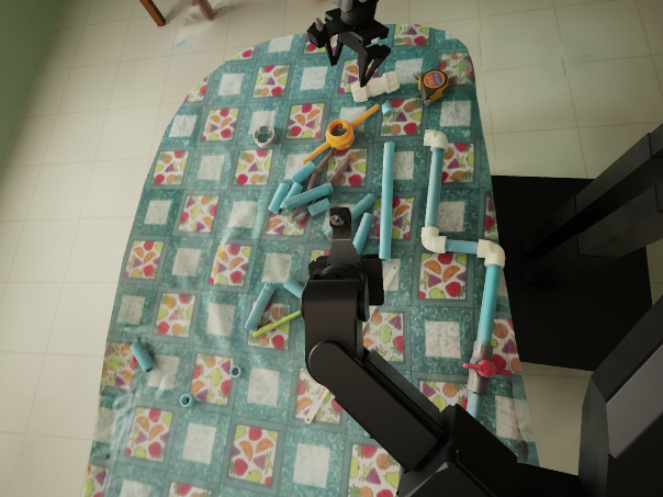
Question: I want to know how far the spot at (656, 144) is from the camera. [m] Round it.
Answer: Approx. 0.55 meters

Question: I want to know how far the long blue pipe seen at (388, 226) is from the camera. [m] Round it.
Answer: Approx. 0.67 meters

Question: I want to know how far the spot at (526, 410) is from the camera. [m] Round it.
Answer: Approx. 0.56 meters

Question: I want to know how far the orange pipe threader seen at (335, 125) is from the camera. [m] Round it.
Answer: Approx. 0.75 meters

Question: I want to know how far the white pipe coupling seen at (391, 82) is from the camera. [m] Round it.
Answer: Approx. 0.74 meters

